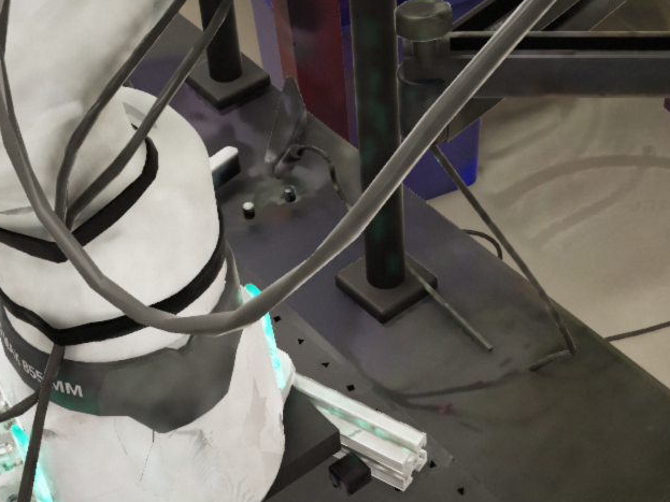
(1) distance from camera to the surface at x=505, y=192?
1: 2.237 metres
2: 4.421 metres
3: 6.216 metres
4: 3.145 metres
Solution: 1: 2.237 metres
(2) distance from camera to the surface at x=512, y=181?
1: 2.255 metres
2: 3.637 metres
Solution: 1: 2.255 metres
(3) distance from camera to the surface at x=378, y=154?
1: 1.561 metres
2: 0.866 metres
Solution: 2: 0.866 metres
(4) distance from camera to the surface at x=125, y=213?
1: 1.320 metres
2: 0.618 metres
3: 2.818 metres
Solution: 2: 0.618 metres
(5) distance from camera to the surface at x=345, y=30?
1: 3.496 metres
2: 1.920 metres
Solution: 2: 1.920 metres
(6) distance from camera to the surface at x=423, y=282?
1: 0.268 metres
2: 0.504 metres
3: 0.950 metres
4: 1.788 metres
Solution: 3: 0.950 metres
